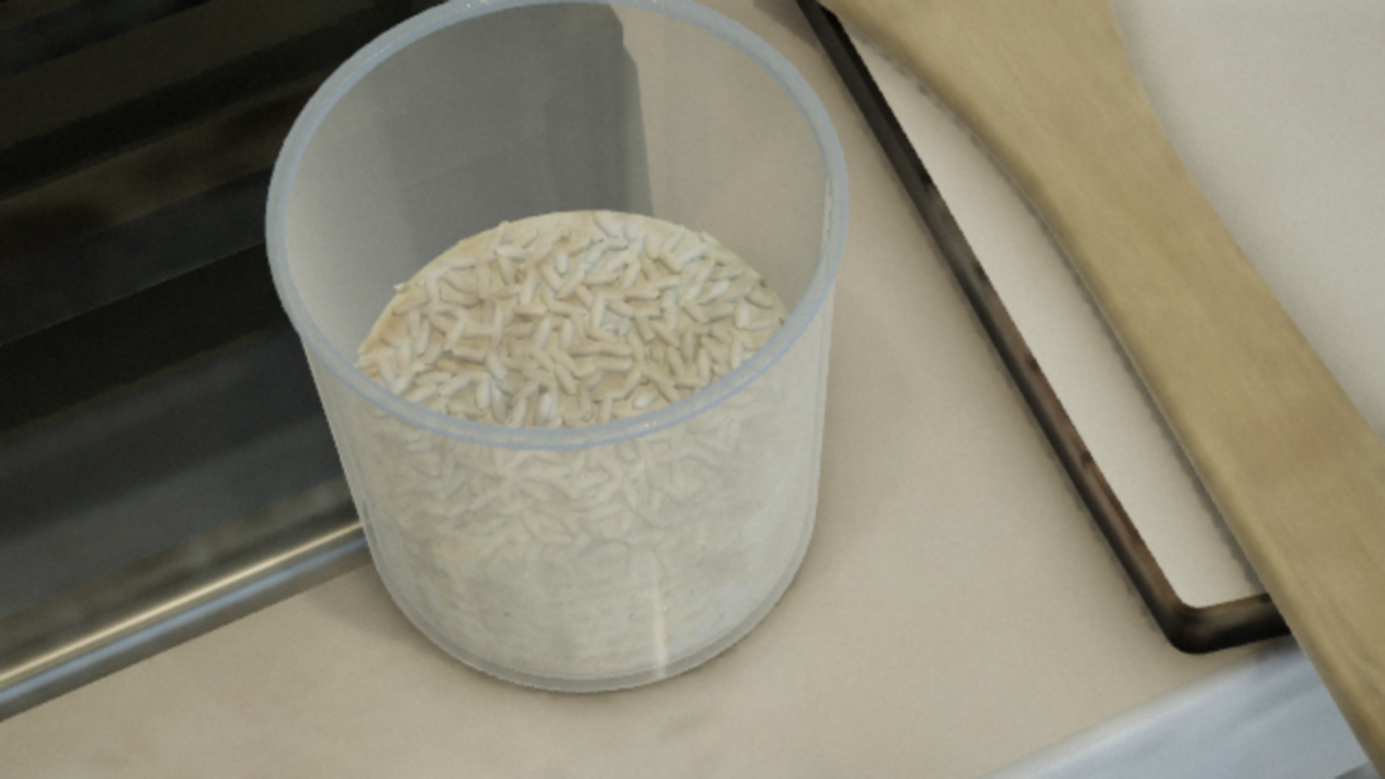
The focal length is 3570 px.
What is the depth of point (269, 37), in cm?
53.1
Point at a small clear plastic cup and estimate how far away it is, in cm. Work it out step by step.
Pixel: (700, 120)
Opposite edges: (302, 346), (830, 346)
Apparent size = 830 - 302 = 528 px
Physical size ~ 6.2 cm
Distance from the camera = focal length * physical size / apparent size = 3570 * 6.2 / 528 = 41.9 cm
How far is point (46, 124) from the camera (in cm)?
52.3
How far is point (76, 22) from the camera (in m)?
0.48
